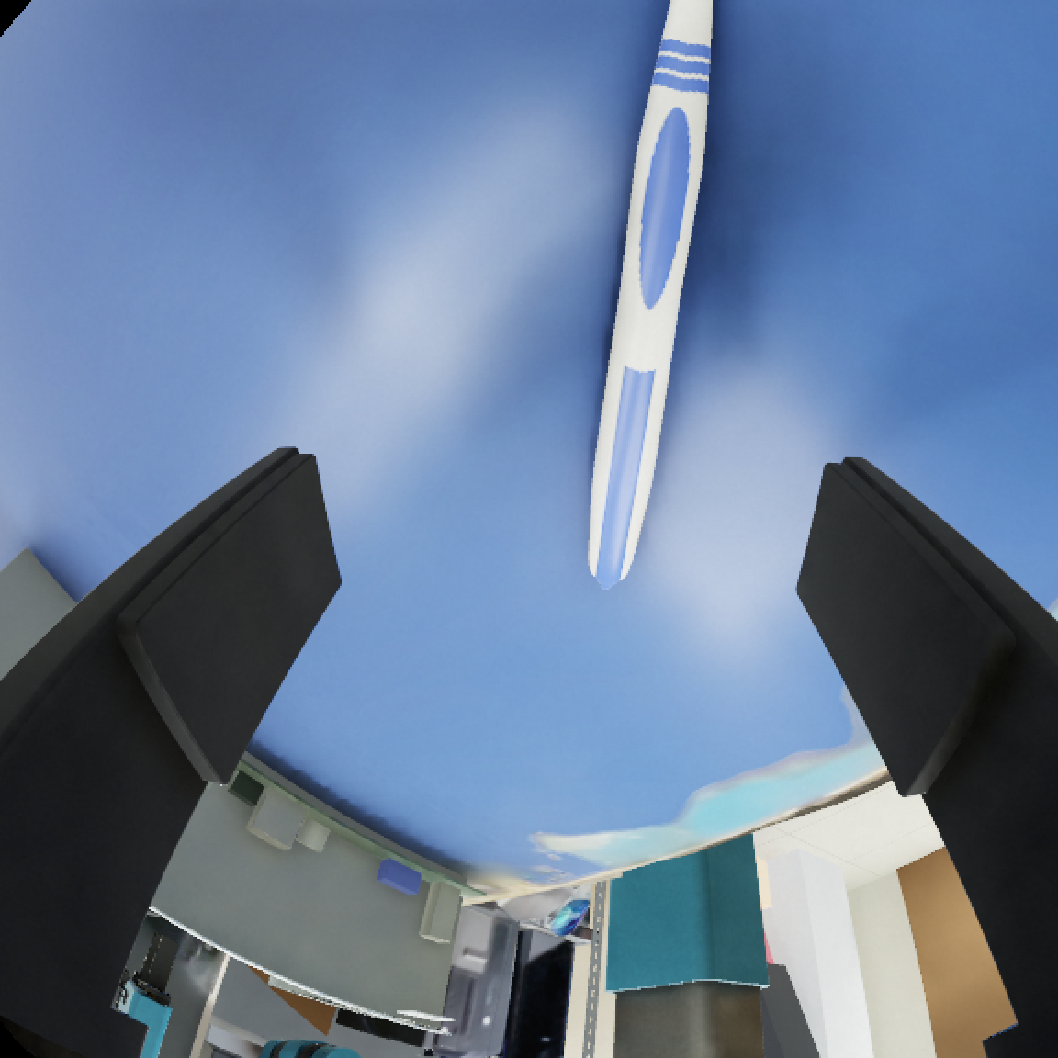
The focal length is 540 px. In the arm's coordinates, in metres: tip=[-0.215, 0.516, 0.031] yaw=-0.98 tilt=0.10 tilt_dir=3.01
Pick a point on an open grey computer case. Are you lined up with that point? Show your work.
Open grey computer case: at (373, 915)
Where the gripper would land: (588, 416)
Gap right in the image ≈ -0.099 m
Gap up in the image ≈ -0.232 m
Image right, in the arm's axes = (cos(yaw), sin(yaw)) = (cos(-0.98), sin(-0.98)) = (0.557, -0.830)
Image up, in the arm's axes = (-sin(yaw), cos(yaw)) = (0.830, 0.557)
Move = gap right × image right + gap up × image up = -0.099 × (0.557, -0.830) + (-0.232) × (0.830, 0.557) = (-0.248, -0.047) m
New position = tip + move = (-0.215, 0.516) + (-0.248, -0.047) = (-0.463, 0.469) m
Distance to move = √((-0.248)² + (-0.047)²) = 0.252 m
Lined up (within 0.02 m)? 0.252 ≥ 0.02, so no
